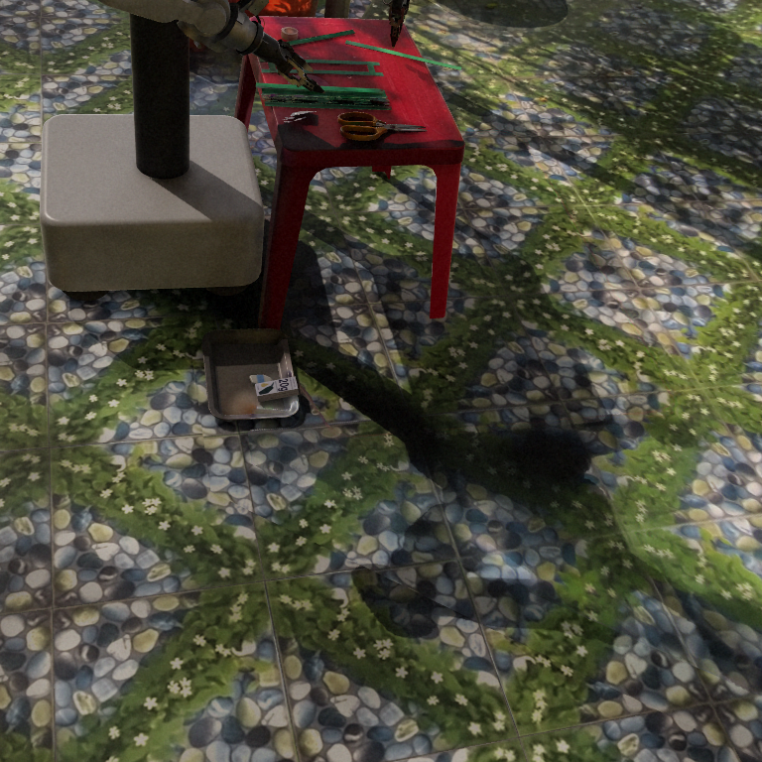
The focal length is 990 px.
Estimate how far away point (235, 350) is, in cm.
239.5
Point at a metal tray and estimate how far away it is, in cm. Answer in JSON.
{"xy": [234, 361], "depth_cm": 236.8}
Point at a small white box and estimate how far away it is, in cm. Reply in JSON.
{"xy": [283, 387], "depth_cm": 227.9}
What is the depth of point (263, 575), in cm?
195.8
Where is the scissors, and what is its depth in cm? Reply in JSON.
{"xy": [382, 127], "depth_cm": 224.4}
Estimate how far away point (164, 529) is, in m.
2.004
